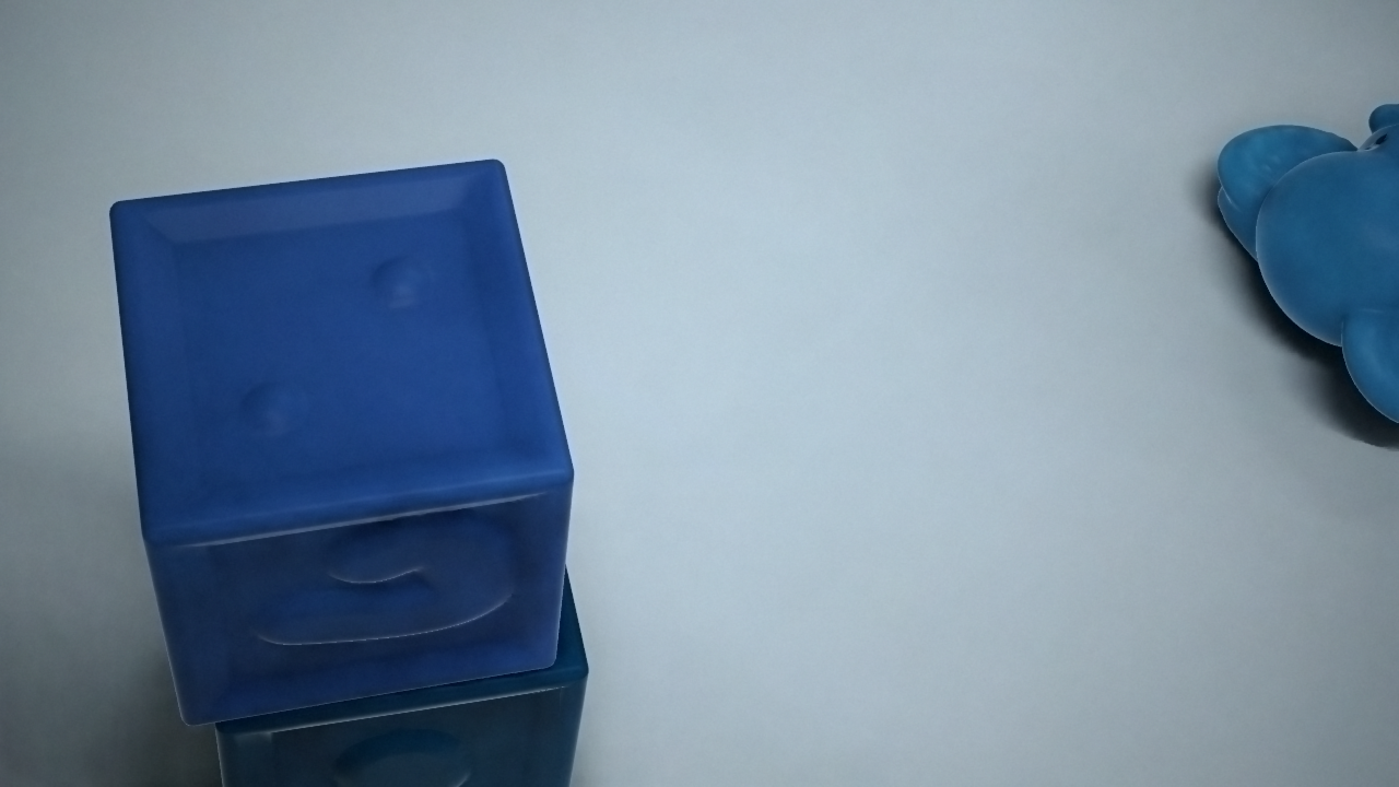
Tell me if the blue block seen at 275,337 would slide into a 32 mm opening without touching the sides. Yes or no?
No.

